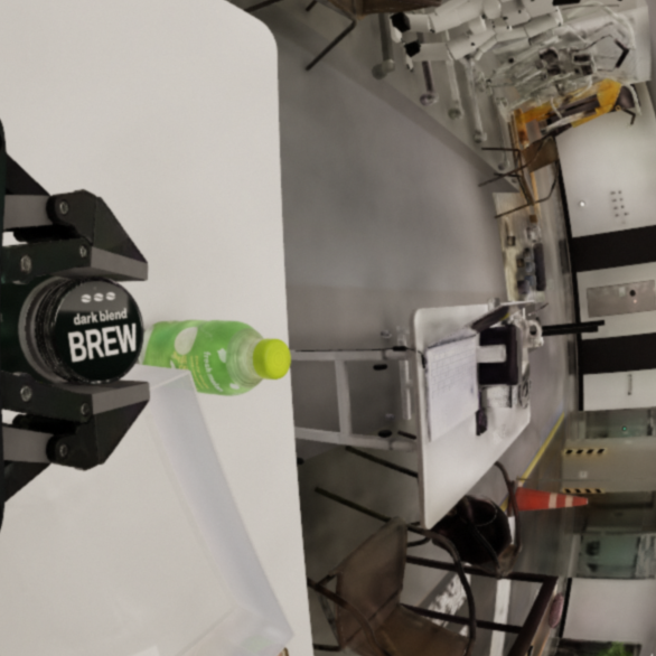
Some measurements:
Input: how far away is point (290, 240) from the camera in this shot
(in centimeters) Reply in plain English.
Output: The distance from the camera to point (290, 240) comes out to 176.0 centimeters.
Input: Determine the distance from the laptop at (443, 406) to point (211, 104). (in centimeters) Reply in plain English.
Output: The distance from the laptop at (443, 406) to point (211, 104) is 96.1 centimeters.
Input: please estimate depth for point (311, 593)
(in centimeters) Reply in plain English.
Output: From the viewpoint of this photo, point (311, 593) is 177.2 centimeters away.
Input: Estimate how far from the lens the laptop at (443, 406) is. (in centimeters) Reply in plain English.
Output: The laptop at (443, 406) is at a depth of 118.3 centimeters.
